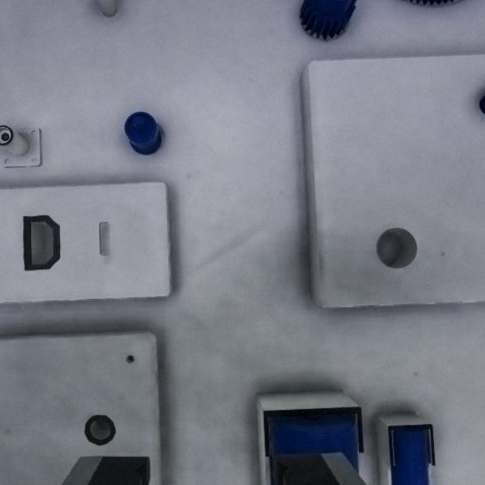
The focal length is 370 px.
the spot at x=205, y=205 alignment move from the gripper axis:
0.001 m to the left, 0.076 m up
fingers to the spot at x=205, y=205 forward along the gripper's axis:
0.083 m
